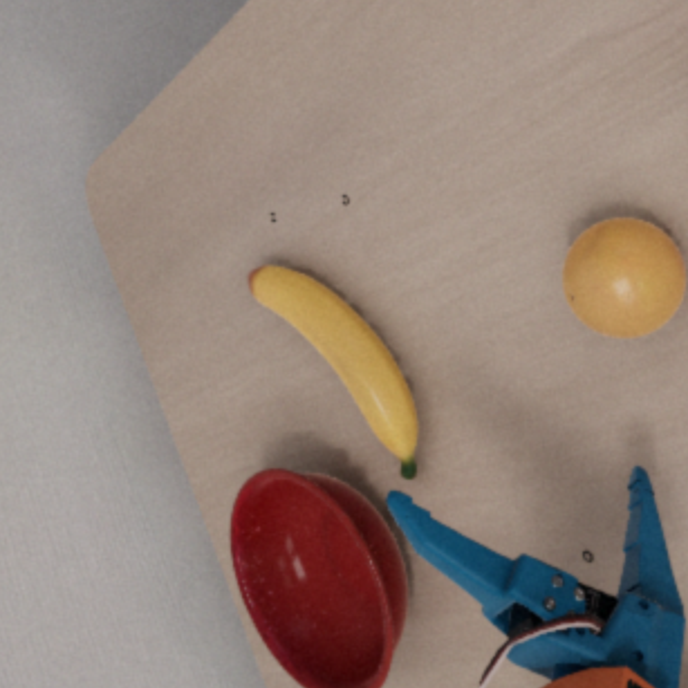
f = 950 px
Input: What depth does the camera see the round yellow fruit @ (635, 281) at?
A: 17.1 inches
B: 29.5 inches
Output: A
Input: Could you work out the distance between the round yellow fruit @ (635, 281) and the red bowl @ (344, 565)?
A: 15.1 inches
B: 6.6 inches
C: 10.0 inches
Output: A
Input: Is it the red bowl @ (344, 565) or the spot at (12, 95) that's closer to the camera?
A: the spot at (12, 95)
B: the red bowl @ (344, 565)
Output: B
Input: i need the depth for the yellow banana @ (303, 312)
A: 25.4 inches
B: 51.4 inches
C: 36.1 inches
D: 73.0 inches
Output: A
